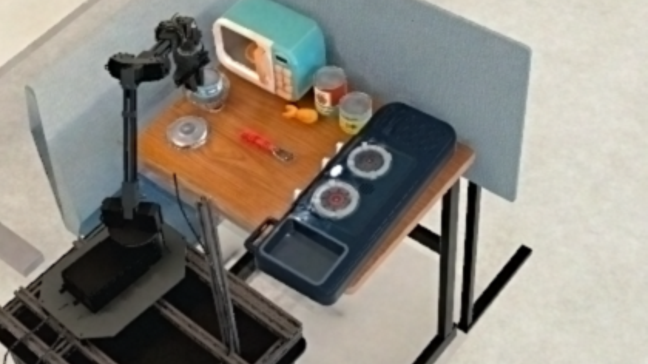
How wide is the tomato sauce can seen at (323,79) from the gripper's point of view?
0.07 m

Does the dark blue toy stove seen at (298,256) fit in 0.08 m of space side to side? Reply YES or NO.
NO

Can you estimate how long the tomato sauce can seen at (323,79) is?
0.10 m

